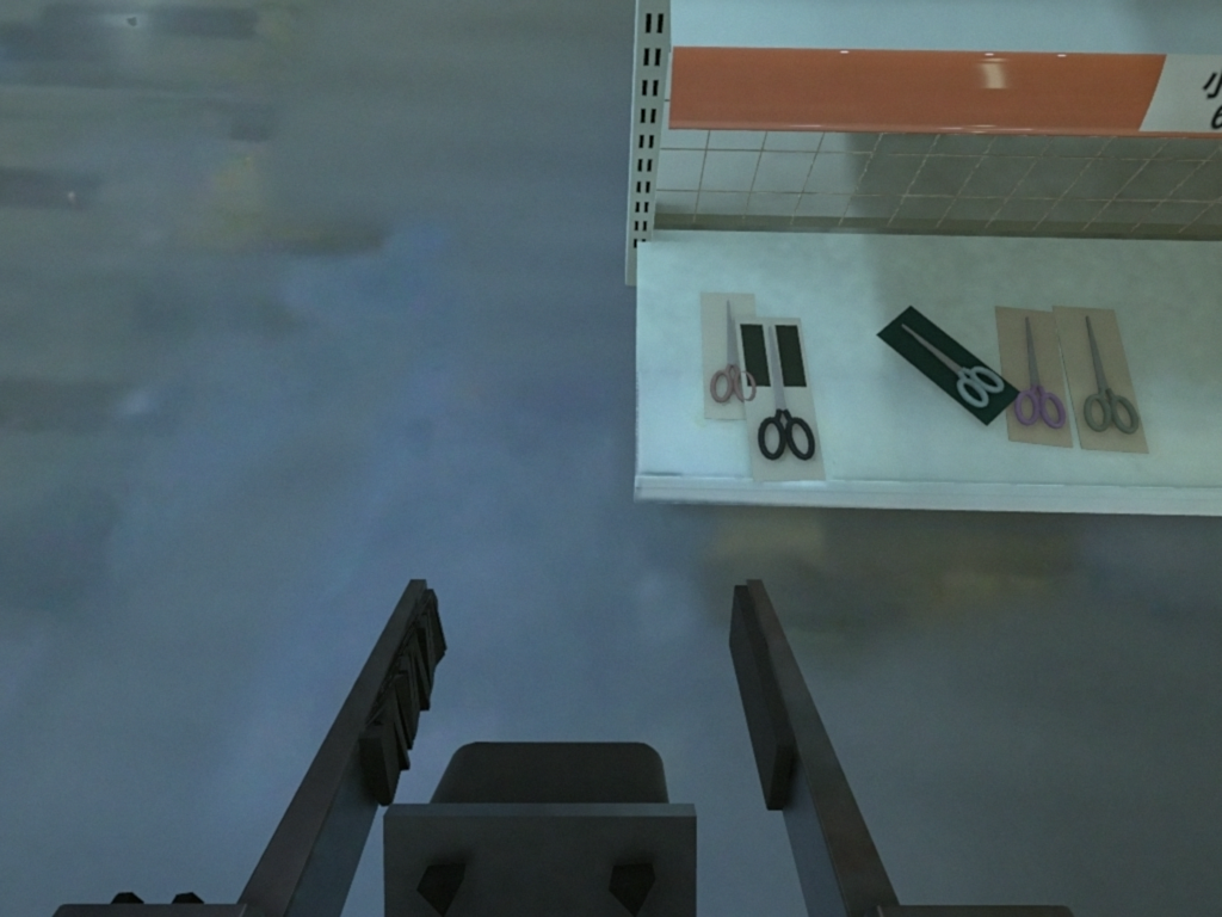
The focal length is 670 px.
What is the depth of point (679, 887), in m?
0.058
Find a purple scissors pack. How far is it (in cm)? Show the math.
Position in the image: (1043, 394)
Edges: (1005, 379), (1063, 373)
Apparent size = √((1063 − 1005)² + (379 − 373)²) = 58 px
True size ≈ 7.1 cm
Depth = focal length × true size ÷ apparent size = 670 × 7.1 ÷ 58 = 82.0 cm
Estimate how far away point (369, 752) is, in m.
0.122
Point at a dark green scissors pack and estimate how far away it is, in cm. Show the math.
Position in the image: (989, 389)
Edges: (893, 319), (1004, 409)
Apparent size = √((1004 − 893)² + (409 − 319)²) = 143 px
True size ≈ 16.5 cm
Depth = focal length × true size ÷ apparent size = 670 × 16.5 ÷ 143 = 77.3 cm
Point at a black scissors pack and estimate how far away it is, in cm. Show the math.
Position in the image: (791, 405)
Edges: (744, 402), (812, 394)
Apparent size = √((812 − 744)² + (402 − 394)²) = 68 px
True size ≈ 8.4 cm
Depth = focal length × true size ÷ apparent size = 670 × 8.4 ÷ 68 = 82.8 cm
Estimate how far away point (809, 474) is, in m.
0.751
